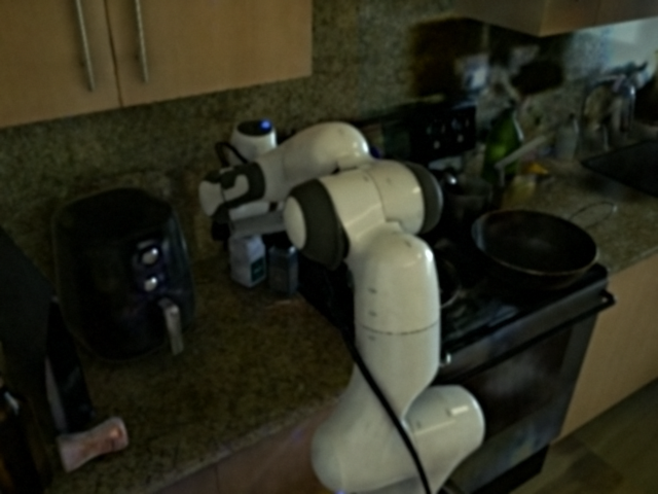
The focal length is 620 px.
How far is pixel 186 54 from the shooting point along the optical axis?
3.724 ft

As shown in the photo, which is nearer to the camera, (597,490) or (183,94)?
(183,94)

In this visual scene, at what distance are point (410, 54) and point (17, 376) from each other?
134.2cm

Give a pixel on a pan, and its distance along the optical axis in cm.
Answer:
(564, 253), 174.2 cm

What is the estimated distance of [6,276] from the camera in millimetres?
1216

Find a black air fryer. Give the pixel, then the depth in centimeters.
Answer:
[99,244], 123.9 centimeters

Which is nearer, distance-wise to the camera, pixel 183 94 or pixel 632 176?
pixel 183 94

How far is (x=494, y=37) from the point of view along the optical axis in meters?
2.009

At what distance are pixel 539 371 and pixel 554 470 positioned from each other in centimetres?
72.9

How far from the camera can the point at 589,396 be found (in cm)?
222.2

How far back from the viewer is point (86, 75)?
1.030 m

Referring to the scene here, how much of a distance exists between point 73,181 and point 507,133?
52.92 inches

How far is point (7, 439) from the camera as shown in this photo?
100.3 centimetres

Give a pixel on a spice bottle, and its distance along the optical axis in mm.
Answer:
(287,284), 1601 mm

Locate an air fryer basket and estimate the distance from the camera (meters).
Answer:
(149, 329), 1.369 meters

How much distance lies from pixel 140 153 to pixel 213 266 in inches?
15.06

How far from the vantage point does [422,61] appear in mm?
1886

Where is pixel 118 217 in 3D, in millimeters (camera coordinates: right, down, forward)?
(-441, -62, 1307)

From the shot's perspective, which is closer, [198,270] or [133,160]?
[133,160]

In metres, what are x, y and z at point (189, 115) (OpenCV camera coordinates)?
(-0.346, -0.326, 1.547)

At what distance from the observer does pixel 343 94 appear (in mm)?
1779
